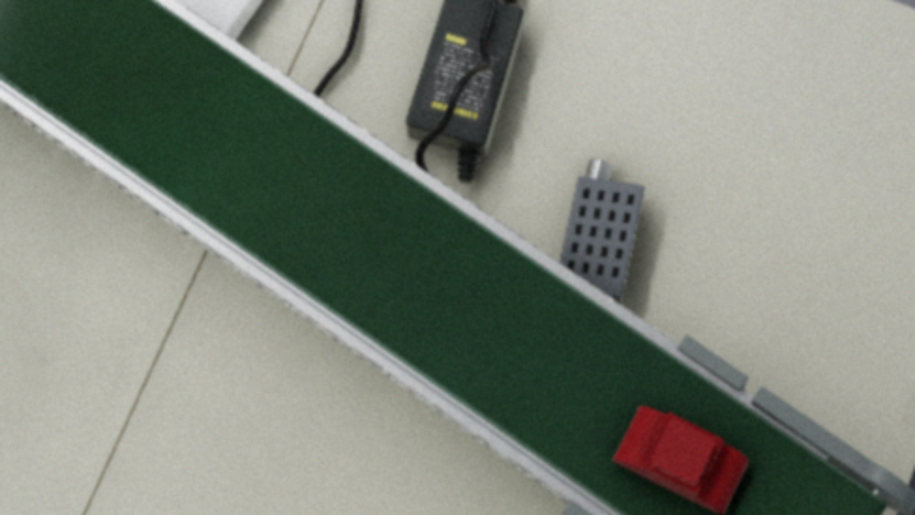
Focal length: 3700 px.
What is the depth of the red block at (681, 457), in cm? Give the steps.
True size ≈ 6.0 cm
Endpoints: (628, 430), (737, 485)
Size in the image = √((737 − 628)² + (485 − 430)²) = 122 px
Distance from the camera = focal length × true size / size in the image = 3700 × 6.0 / 122 = 182.0 cm
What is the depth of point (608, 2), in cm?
201.1
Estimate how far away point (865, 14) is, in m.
1.997
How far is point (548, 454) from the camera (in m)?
1.876
